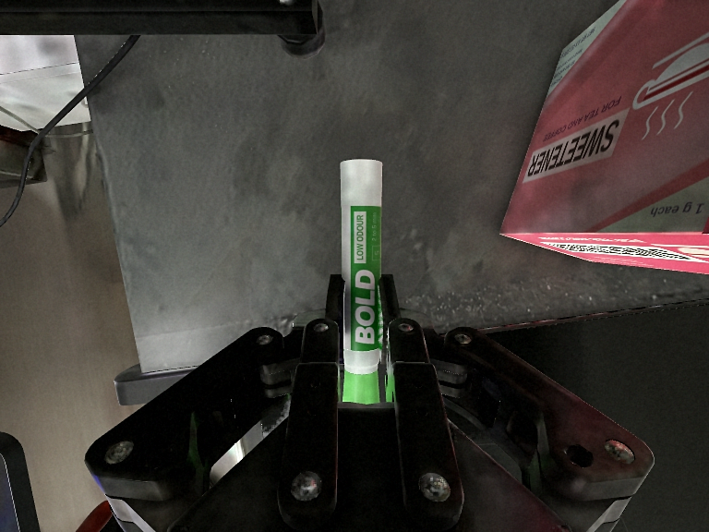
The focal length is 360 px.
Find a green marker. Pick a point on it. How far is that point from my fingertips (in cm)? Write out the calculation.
Where the fingertips would meet: pixel (361, 292), depth ≈ 17.1 cm
Green marker: pixel (354, 244), depth ≈ 15.5 cm
Forward = object depth - fingertip depth = 15.5 - 17.1 = -1.6 cm
Right of the fingertips ≈ -0.3 cm
Down from the fingertips ≈ -2.2 cm
Straight-line distance = sqrt(forward^2 + right^2 + down^2) = sqrt((-1.6)^2 + (-0.3)^2 + (-2.2)^2) = 2.7 cm
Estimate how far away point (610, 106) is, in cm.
16.1
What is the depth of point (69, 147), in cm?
116.1
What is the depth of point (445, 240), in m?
0.248
